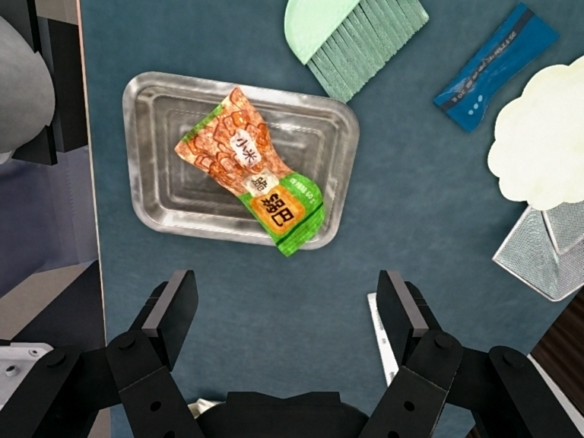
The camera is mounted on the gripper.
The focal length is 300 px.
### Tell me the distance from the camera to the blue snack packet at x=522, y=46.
Approximately 30.1 cm

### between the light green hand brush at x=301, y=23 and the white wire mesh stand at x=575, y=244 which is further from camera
The white wire mesh stand

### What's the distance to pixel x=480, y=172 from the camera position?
Approximately 37.1 cm

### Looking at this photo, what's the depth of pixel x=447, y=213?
Approximately 39.5 cm

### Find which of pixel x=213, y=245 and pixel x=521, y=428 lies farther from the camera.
Pixel x=213, y=245

